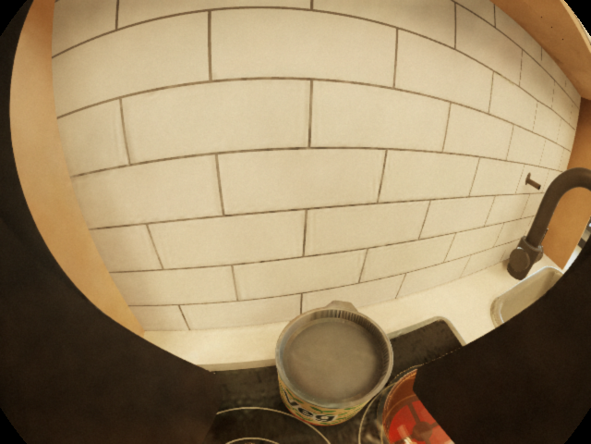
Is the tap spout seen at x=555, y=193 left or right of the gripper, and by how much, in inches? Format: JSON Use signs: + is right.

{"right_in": 11.7}

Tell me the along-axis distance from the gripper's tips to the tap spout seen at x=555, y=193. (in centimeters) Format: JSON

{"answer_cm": 8.8}

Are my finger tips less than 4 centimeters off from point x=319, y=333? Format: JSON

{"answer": false}

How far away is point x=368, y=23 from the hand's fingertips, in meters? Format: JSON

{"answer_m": 0.170}

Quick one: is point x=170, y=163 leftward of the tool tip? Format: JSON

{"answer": true}

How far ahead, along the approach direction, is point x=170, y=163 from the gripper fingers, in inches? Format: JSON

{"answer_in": 1.6}

